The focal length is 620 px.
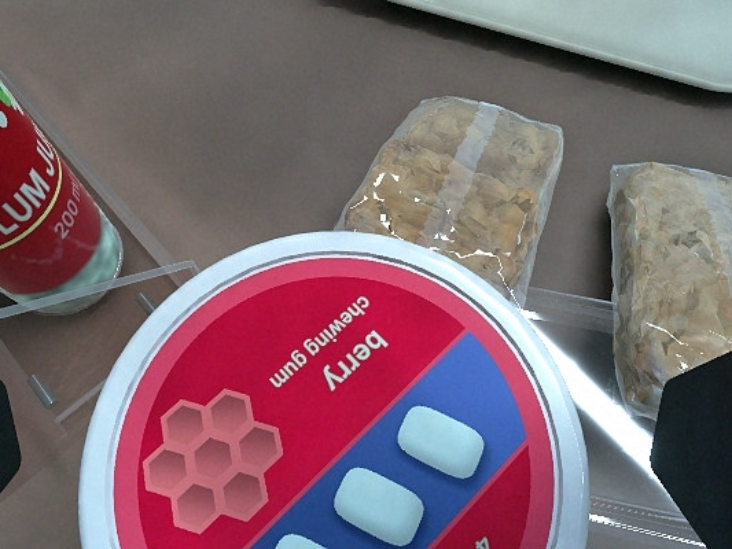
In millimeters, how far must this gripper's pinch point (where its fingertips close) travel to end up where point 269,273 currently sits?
19

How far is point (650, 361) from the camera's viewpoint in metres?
0.20

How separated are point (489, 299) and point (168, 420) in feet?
0.13

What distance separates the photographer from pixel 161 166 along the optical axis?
28.3cm

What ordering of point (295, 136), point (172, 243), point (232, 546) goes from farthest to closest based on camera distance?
point (295, 136)
point (172, 243)
point (232, 546)

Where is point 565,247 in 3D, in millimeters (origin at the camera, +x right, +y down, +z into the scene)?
(86, -11, 270)

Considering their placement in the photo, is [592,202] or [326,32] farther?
[326,32]

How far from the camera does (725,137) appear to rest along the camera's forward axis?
0.29 metres

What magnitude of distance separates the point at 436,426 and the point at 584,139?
25.5 cm

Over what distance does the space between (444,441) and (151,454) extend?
0.03m

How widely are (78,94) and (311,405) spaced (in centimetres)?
28.5

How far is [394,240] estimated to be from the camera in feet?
0.25

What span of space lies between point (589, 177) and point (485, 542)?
0.25 meters

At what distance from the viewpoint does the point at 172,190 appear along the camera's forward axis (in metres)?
0.28

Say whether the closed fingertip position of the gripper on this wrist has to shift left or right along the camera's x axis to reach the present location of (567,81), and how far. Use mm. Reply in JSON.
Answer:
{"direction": "right", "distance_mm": 101}

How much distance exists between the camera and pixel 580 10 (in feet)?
1.04

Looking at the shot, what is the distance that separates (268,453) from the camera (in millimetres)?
66

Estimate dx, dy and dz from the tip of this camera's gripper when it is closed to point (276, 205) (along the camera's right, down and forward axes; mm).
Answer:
(-36, -48, 204)

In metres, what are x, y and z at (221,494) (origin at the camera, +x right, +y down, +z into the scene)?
(-0.015, 0.023, 0.065)

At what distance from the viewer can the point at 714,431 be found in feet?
0.20

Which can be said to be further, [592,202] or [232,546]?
[592,202]

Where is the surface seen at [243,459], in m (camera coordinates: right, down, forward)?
(-0.013, 0.020, 0.066)

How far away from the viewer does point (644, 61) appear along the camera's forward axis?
30.5cm

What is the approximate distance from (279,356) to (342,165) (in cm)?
22.2

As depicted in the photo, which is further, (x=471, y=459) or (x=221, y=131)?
(x=221, y=131)

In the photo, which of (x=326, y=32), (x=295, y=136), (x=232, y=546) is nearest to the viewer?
(x=232, y=546)
